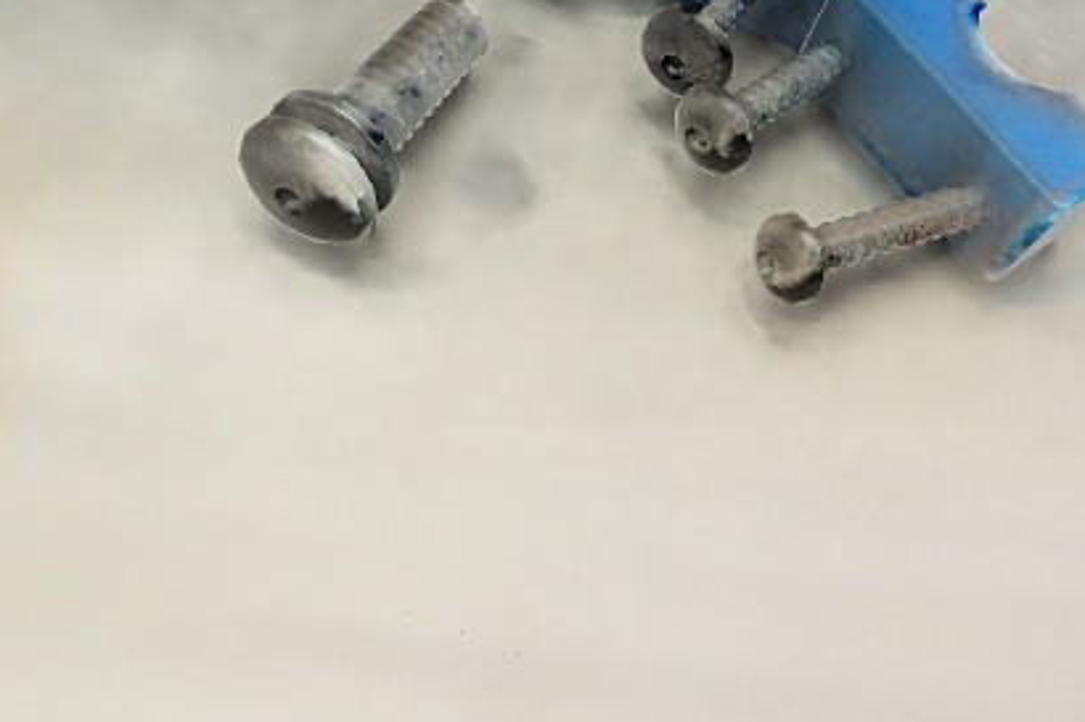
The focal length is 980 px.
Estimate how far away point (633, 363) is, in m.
0.070
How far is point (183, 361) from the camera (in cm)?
6.2
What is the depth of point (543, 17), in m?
0.082
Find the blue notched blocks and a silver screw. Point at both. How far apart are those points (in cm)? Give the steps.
Blue notched blocks: at (1004, 133), depth ≈ 7.4 cm
Silver screw: at (292, 162), depth ≈ 6.0 cm
Offset across the image ≈ 4.9 cm
Depth offset = 7.4 - 6.0 = 1.4 cm
Distance = sqrt(offset across the image^2 + depth offset^2) = sqrt(4.9^2 + 1.4^2) = 5.1 cm
